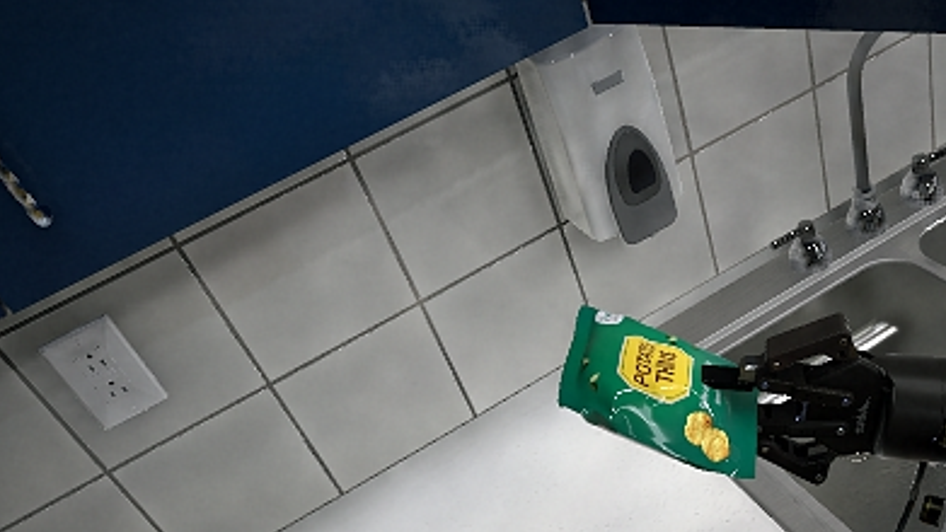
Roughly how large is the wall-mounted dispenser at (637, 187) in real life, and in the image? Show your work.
True span: about 14.0 cm
Edges: (622, 125), (650, 236)
Span in the image = sqrt((650 - 622)^2 + (236 - 125)^2) = 114 px
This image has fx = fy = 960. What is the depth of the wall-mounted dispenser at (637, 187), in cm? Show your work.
Depth = focal length * true span / span in the image = 960 * 14.0 / 114 = 117.9 cm
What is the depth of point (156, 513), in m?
1.14
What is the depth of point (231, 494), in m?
1.17
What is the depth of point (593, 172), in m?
1.08
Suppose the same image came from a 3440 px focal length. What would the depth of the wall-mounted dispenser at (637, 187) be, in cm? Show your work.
Depth = focal length * true span / span in the image = 3440 * 14.0 / 114 = 422.5 cm
